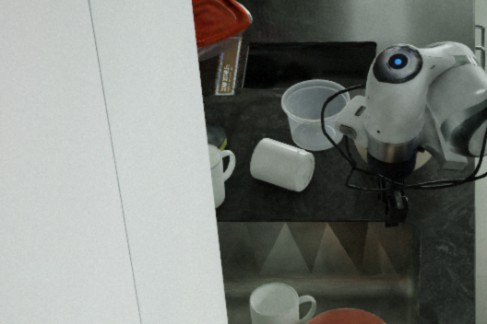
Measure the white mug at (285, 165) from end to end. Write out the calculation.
Physical size ≈ 10.8 cm
Opposite edges: (251, 154), (312, 174)
Apparent size = √((312 − 251)² + (174 − 154)²) = 64 px
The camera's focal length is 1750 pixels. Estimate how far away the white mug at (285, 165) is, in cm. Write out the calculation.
Distance = focal length × physical size / apparent size = 1750 × 10.8 / 64 = 295.3 cm
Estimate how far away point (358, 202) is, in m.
2.89
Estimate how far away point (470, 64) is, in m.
2.51
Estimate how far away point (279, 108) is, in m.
3.09
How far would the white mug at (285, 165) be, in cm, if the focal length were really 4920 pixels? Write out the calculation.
Distance = focal length × physical size / apparent size = 4920 × 10.8 / 64 = 830.2 cm
